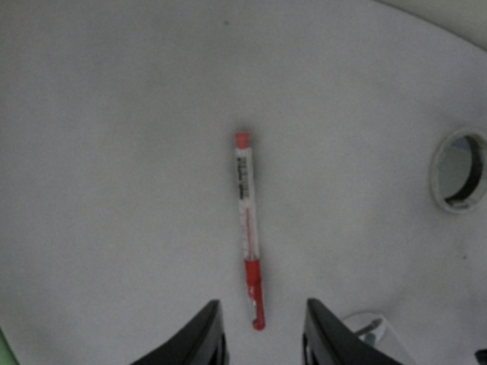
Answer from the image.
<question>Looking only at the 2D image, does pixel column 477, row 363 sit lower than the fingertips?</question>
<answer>yes</answer>
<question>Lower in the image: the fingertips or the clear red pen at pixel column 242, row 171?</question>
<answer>the fingertips</answer>
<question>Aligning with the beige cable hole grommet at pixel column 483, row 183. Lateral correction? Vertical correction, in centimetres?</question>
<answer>17.9 cm right and 1.6 cm up</answer>
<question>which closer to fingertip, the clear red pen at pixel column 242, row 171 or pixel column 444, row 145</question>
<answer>the clear red pen at pixel column 242, row 171</answer>
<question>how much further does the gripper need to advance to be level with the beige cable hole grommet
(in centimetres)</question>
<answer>9.8 cm</answer>
